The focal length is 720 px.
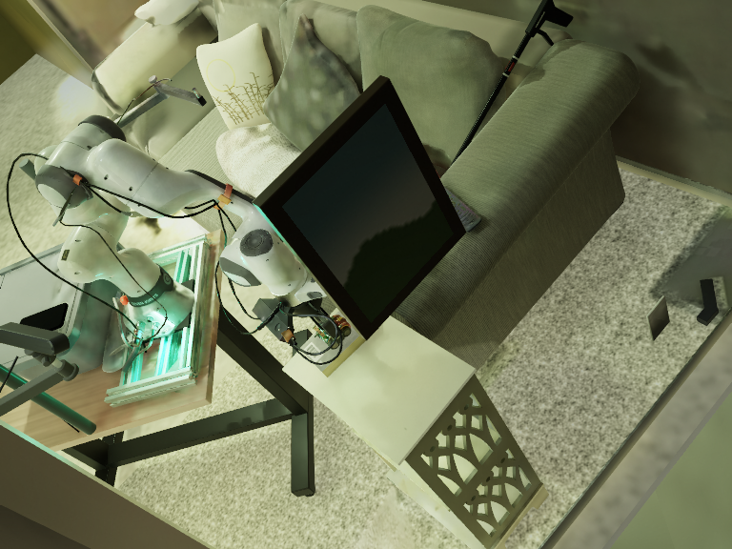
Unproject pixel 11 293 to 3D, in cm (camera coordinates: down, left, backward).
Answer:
(5.5, 104.7, -213.2)

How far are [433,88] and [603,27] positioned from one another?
0.55 metres

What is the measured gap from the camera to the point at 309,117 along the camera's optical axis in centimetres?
264.9

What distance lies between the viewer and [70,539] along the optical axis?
92.4 cm

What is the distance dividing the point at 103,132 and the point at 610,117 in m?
1.31

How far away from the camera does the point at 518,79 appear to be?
7.017 ft

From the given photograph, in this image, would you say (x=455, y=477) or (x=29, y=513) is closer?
(x=29, y=513)

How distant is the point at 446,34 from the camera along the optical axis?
2059 mm

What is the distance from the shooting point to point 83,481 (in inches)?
35.29

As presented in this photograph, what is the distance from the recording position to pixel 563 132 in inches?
75.61

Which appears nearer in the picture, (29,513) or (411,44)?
(29,513)

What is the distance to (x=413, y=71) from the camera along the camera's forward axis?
2172 mm

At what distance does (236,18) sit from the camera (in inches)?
117.09

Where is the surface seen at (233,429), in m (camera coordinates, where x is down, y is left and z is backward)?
(0.541, 0.461, -2.519)

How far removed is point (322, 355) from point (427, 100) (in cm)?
94.1

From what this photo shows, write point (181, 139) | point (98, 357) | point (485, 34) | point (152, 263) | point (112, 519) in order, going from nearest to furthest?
point (112, 519)
point (152, 263)
point (98, 357)
point (485, 34)
point (181, 139)

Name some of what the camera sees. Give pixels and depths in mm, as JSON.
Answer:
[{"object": "cream patterned pillow", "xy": [242, 85], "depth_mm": 2922}, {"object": "white side table", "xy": [406, 378], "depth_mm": 1591}, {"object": "black rod", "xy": [556, 13], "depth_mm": 2060}]

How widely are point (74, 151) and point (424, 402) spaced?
0.89m
